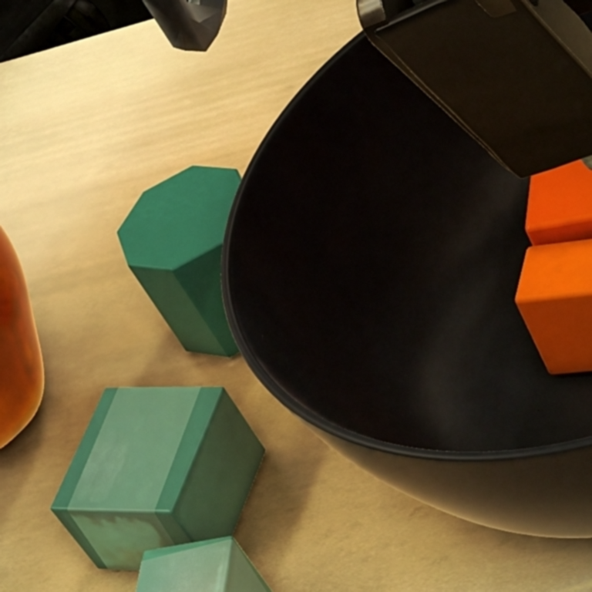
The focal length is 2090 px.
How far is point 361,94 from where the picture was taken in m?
0.539

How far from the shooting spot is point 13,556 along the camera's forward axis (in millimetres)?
556

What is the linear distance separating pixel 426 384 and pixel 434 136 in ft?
0.226

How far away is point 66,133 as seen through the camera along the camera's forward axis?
2.227 feet

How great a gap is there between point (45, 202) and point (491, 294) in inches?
6.95

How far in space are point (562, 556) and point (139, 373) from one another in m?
0.152

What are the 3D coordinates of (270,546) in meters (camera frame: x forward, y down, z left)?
(0.521, 0.062, 0.006)

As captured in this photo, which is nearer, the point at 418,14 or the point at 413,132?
the point at 418,14

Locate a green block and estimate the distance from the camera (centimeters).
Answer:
(126,460), 52.2 centimeters

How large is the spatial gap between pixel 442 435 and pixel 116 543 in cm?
8.7

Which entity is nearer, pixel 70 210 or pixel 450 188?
pixel 450 188

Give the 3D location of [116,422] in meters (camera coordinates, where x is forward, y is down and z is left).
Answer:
(0.533, 0.032, 0.046)

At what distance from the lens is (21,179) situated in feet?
2.204

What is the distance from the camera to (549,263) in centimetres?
50.2

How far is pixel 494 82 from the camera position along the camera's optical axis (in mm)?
352

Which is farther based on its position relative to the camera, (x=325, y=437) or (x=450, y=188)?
(x=450, y=188)

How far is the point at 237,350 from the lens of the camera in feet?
1.876

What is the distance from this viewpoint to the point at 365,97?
1.772 feet
